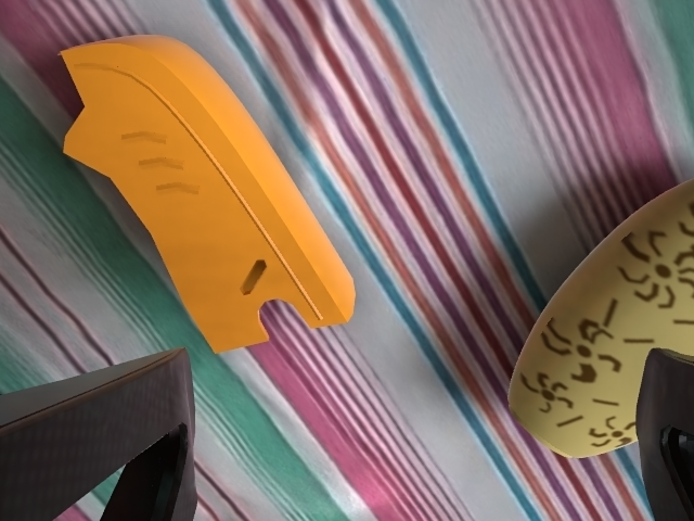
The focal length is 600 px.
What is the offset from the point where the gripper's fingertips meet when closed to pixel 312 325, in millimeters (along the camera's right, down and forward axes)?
(-17, -6, 37)

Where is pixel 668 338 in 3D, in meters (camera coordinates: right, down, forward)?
(0.065, 0.016, 0.122)

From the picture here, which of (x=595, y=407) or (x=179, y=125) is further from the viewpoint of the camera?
(x=595, y=407)

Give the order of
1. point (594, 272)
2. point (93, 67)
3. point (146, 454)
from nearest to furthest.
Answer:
1. point (146, 454)
2. point (93, 67)
3. point (594, 272)

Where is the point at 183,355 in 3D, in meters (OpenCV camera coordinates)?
(-0.023, 0.014, 0.087)

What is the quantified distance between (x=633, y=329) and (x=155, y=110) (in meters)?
0.103

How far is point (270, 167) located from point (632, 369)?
0.281ft

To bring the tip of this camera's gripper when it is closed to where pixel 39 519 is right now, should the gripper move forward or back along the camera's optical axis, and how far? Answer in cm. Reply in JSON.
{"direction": "back", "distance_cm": 4.2}

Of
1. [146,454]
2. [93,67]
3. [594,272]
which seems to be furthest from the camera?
[594,272]

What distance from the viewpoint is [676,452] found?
82mm

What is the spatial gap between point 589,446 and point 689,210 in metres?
0.057

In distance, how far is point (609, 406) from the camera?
0.426 ft

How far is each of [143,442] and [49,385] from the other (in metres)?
0.013

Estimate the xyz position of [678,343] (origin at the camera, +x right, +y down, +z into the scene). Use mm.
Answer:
(67, 17, 122)

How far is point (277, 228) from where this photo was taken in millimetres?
118

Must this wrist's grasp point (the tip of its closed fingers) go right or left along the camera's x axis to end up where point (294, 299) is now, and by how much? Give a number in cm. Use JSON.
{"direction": "left", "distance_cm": 2.1}

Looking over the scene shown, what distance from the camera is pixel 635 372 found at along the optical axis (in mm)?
125

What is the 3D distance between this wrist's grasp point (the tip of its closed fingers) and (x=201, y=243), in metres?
0.054

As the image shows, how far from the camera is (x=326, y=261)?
0.128 metres

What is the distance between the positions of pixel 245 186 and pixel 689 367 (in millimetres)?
79

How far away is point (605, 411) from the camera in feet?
0.429

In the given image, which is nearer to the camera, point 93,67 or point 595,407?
point 93,67

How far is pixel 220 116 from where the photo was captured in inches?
4.39

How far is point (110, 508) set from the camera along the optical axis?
0.075 m

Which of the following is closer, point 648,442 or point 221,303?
point 648,442

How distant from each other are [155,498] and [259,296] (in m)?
0.053

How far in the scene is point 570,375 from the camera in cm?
13.0
